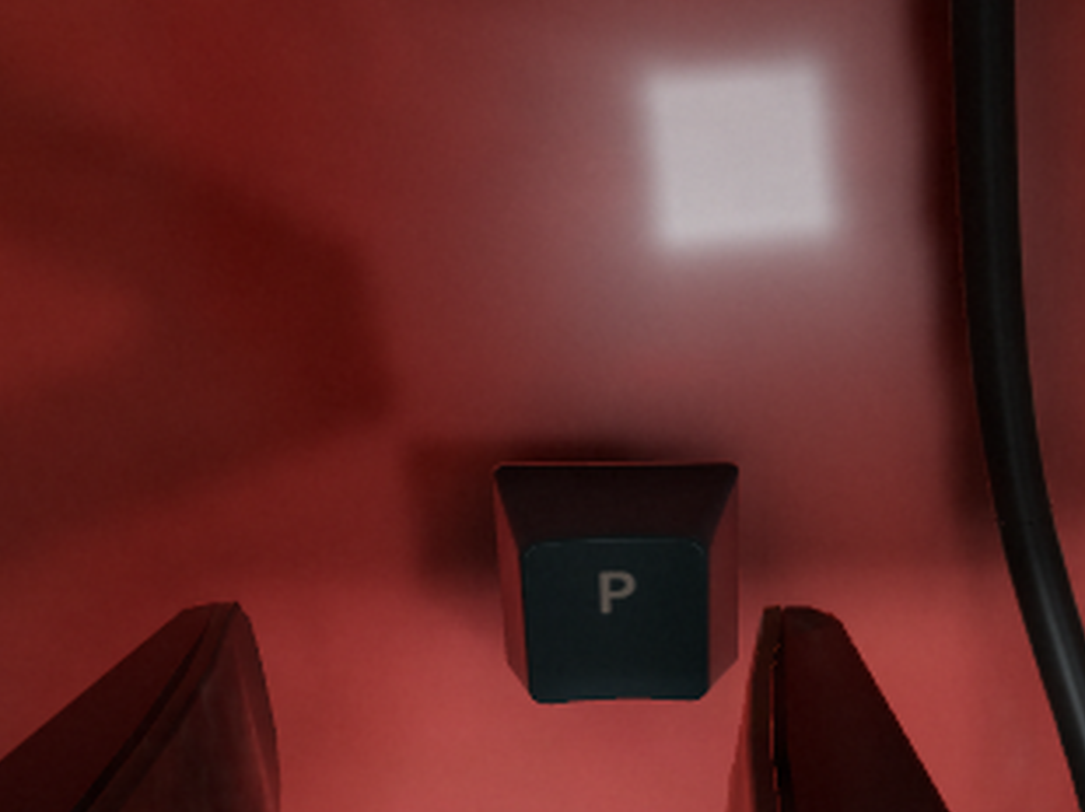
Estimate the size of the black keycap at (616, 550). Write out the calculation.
Actual size: about 1.7 cm
Endpoints: (616, 462), (616, 700)
Apparent size = 700 - 462 = 238 px
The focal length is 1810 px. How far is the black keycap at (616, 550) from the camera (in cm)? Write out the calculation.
Depth = focal length * actual size / apparent size = 1810 * 1.7 / 238 = 12.9 cm
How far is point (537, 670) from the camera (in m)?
0.129
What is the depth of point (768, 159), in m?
0.120
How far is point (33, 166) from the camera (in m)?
0.119
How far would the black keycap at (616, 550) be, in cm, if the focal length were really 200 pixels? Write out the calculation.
Depth = focal length * actual size / apparent size = 200 * 1.7 / 238 = 1.4 cm
